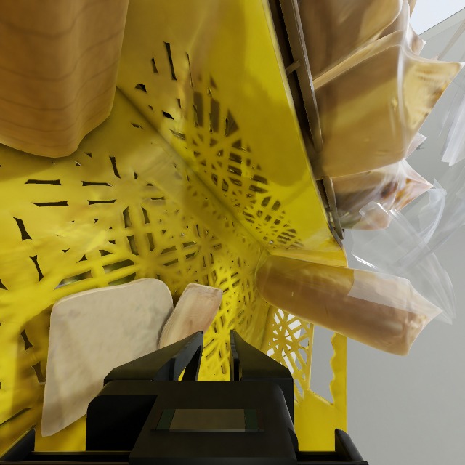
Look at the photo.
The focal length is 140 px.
Find: distance between gripper tips and the spot at pixel (277, 258).
Answer:
25.0 cm
How far away is the spot at pixel (405, 17) from the hand's fingertips?
Answer:
36.9 cm
How far does the spot at pixel (225, 375) sit to either side of the jaws?
Answer:
0.1 cm right
in gripper frame, up/down to the spot at pixel (225, 375)?
Answer:
16.5 cm down
how far till the fingertips are even with the spot at pixel (225, 375)
Answer:
14.2 cm
